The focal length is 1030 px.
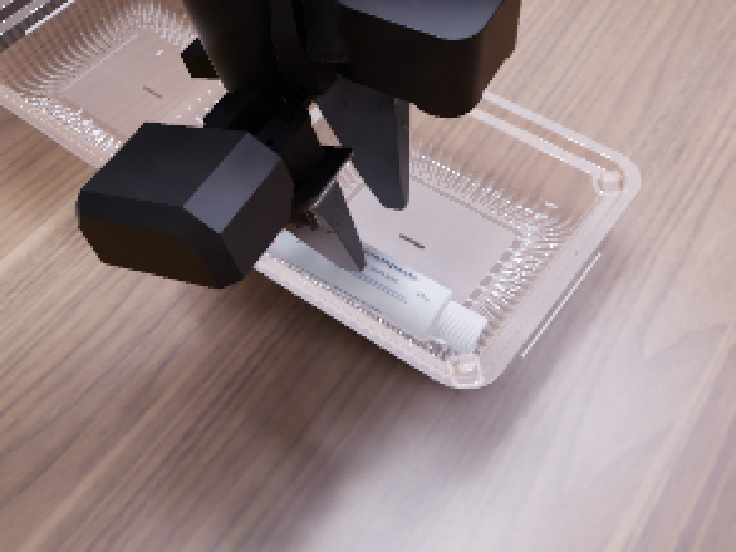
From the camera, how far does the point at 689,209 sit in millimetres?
472

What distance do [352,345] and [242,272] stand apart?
0.140 metres

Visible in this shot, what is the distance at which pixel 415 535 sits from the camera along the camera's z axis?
1.254ft

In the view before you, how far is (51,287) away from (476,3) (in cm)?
24.9

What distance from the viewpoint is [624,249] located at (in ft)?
1.506

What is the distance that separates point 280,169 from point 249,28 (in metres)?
0.046

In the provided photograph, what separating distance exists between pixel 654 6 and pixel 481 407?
0.273 meters

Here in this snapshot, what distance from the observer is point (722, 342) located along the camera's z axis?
430mm

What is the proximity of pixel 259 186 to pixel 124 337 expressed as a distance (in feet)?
0.533

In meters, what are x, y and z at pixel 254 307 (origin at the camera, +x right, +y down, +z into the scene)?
(-0.049, 0.013, 0.443)

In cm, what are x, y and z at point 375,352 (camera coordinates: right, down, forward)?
(0.3, 3.1, 42.9)

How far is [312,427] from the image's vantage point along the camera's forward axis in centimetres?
40.8

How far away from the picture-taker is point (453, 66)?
28.7 cm

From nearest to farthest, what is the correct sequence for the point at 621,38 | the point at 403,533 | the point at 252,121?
1. the point at 252,121
2. the point at 403,533
3. the point at 621,38

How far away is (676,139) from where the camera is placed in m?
0.499

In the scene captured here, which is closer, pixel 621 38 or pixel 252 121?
pixel 252 121

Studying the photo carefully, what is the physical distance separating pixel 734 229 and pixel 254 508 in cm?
24.5

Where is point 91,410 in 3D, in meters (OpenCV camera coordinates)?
(-0.110, 0.053, 0.414)

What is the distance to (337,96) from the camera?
391 mm

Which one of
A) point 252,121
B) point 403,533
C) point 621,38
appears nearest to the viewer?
point 252,121

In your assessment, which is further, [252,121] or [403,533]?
[403,533]

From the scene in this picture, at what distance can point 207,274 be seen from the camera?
296mm
